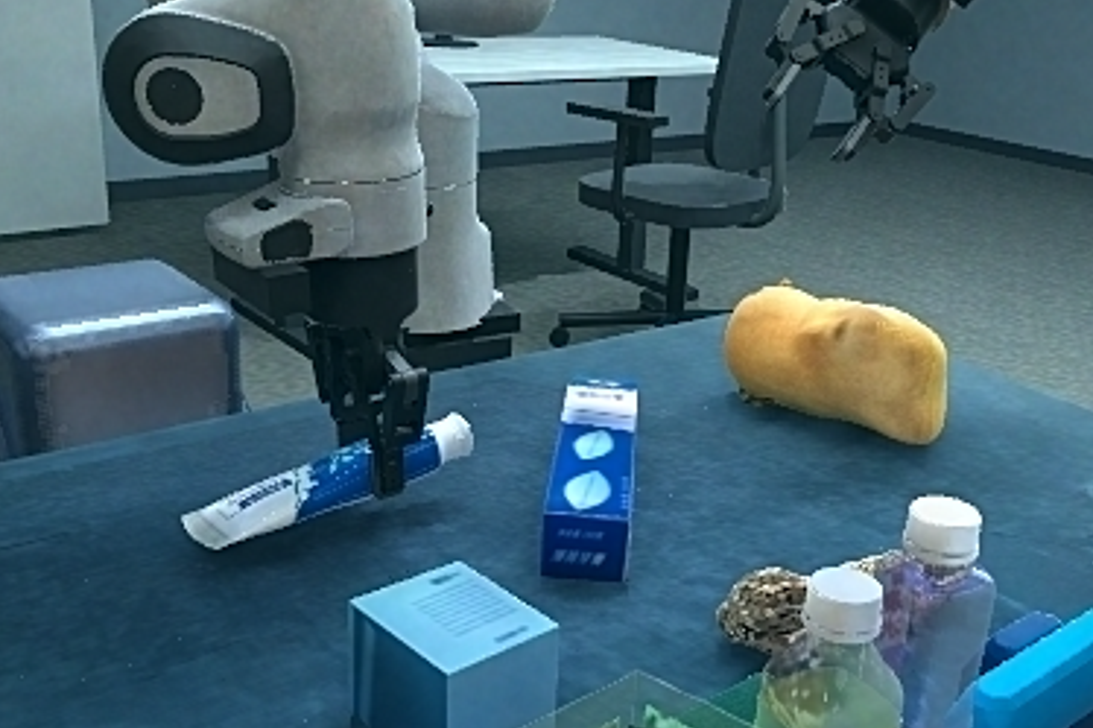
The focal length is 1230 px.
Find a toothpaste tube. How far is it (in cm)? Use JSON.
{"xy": [308, 489], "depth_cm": 79.8}
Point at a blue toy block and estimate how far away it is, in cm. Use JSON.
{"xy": [1044, 723], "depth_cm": 59.7}
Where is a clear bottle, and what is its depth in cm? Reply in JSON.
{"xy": [857, 694], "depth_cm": 49.6}
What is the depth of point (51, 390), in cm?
109.8
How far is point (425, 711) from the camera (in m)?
0.59
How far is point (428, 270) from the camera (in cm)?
118.4
